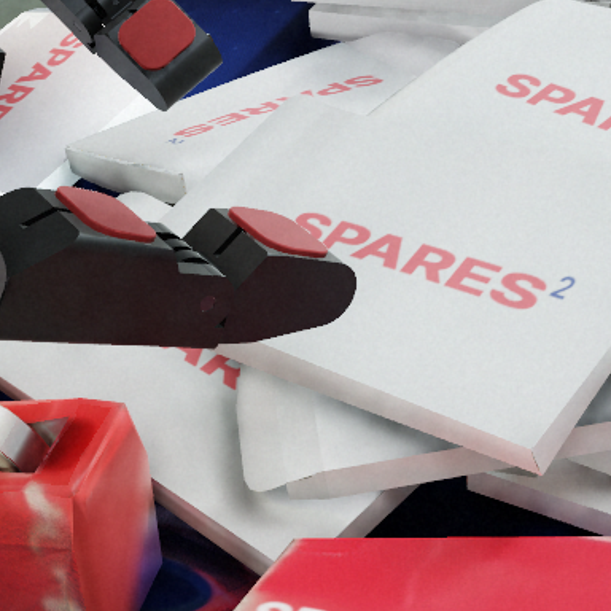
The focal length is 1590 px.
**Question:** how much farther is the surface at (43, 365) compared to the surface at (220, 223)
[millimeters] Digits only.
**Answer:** 150

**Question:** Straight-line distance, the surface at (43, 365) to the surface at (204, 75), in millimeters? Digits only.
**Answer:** 181

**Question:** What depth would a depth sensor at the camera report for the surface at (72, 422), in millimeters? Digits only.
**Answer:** 617

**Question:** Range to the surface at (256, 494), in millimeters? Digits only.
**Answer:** 641

